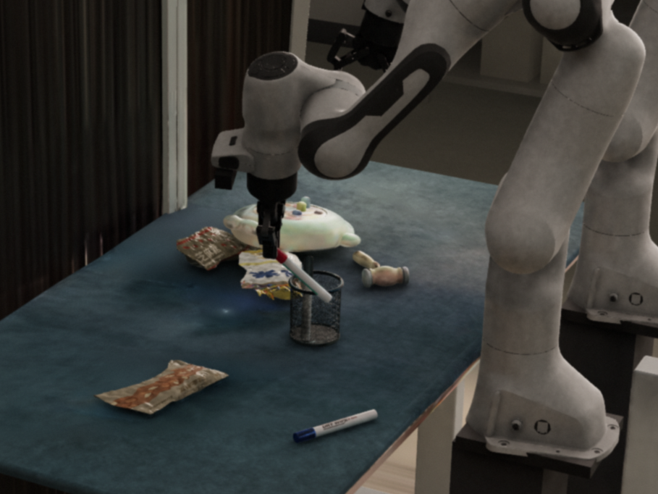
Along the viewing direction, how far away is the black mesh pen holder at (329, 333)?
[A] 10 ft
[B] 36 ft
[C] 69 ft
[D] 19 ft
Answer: [A] 10 ft
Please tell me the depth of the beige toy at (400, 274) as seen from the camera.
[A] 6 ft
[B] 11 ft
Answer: [B] 11 ft
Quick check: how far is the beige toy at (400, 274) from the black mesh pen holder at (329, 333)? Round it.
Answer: 1 ft
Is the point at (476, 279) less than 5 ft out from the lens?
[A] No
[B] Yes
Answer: [A] No
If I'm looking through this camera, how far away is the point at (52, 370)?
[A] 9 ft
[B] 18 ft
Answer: [A] 9 ft
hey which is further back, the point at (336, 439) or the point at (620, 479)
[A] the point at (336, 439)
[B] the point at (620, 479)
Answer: [B] the point at (620, 479)
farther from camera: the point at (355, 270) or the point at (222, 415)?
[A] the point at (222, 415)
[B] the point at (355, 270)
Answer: [B] the point at (355, 270)
